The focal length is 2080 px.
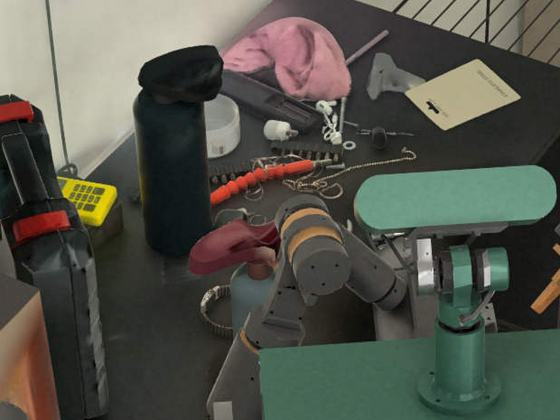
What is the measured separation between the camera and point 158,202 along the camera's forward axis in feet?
7.973

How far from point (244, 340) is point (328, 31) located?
3.006ft

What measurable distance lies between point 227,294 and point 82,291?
322 millimetres

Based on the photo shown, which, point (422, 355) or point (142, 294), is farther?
point (142, 294)

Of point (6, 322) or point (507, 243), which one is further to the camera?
point (507, 243)

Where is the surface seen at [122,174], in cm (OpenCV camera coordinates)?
(-19.7, -4.4, 260.6)

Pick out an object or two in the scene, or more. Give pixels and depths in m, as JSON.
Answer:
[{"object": "beige cardboard tag", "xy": [453, 89], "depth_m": 2.713}, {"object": "dark bottle", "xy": [165, 224], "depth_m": 2.449}, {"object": "pink cloth", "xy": [294, 62], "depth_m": 2.722}]

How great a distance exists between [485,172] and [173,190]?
0.854m

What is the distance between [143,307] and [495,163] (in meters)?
0.496

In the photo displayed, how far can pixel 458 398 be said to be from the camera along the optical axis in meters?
1.650

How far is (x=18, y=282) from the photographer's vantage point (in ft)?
6.749

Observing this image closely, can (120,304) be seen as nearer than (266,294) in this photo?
No

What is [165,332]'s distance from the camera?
2387mm

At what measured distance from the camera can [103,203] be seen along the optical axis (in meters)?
2.477

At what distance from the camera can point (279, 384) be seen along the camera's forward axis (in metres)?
1.695

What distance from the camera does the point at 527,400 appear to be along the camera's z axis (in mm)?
1659

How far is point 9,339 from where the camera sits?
2025mm

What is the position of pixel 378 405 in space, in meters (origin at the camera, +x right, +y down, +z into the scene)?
(0.078, 0.156, 1.663)
